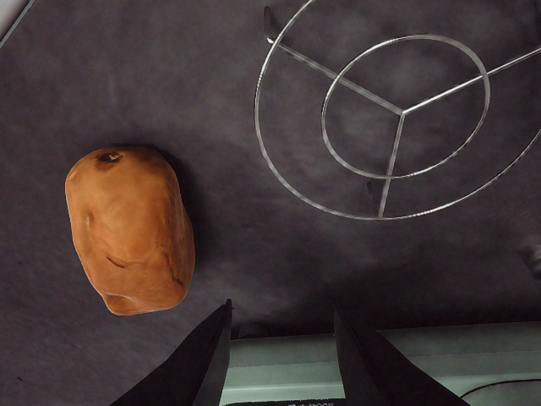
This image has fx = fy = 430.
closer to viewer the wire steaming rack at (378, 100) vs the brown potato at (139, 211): The wire steaming rack.
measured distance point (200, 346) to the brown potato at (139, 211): 3 inches.
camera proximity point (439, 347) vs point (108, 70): Point (108, 70).
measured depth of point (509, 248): 10 inches.
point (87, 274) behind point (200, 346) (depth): 3 inches.
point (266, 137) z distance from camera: 8 inches.
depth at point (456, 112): 8 inches.
